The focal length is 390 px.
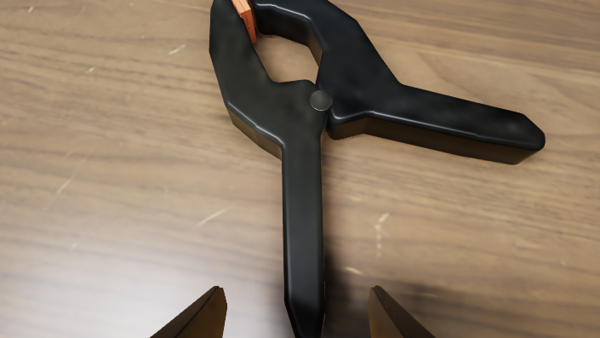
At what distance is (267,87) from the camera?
163 mm

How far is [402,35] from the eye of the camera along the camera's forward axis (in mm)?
197

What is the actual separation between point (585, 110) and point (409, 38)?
9.0 centimetres

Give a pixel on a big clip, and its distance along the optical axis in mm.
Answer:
(482,131), 157 mm

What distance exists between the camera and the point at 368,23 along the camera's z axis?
0.656ft

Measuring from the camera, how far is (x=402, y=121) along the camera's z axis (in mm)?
159

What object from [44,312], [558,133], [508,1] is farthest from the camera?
[508,1]

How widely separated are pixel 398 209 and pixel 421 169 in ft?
0.072

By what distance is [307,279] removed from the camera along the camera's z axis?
0.455 feet

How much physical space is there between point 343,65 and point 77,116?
128mm

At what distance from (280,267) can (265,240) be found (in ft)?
0.043

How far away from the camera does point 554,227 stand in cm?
16.6

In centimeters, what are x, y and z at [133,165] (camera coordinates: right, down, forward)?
(-7.6, -0.2, 17.7)

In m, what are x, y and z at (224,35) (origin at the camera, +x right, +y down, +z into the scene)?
(-0.034, -0.059, 0.171)

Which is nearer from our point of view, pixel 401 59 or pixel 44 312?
pixel 44 312

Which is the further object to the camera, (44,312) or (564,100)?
(564,100)

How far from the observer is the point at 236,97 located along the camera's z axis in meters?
0.162

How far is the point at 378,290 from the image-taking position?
110mm
